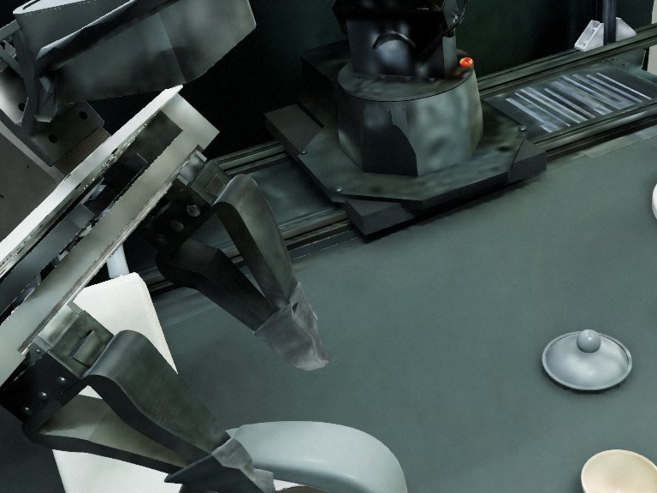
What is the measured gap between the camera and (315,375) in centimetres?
57.9

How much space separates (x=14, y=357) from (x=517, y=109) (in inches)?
29.50

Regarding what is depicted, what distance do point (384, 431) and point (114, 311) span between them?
186 mm

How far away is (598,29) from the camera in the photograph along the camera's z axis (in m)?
0.939

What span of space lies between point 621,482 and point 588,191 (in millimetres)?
336

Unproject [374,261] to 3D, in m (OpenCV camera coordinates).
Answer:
(0.039, 0.013, 0.687)

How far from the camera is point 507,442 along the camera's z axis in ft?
1.634

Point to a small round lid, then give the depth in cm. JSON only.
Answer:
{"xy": [580, 369], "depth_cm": 52.3}

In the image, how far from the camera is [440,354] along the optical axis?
0.575m

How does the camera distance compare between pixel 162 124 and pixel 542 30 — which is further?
pixel 542 30

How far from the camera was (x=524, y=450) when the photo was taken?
1.608ft

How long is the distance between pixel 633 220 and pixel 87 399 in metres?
0.529

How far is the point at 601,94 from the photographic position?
89.0 cm

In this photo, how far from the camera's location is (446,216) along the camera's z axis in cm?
72.7

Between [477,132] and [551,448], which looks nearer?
[551,448]

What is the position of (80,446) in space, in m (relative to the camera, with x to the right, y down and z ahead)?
(-0.079, 0.064, 0.263)

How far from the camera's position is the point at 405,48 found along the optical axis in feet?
2.309

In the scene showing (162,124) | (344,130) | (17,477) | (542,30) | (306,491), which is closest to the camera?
(162,124)
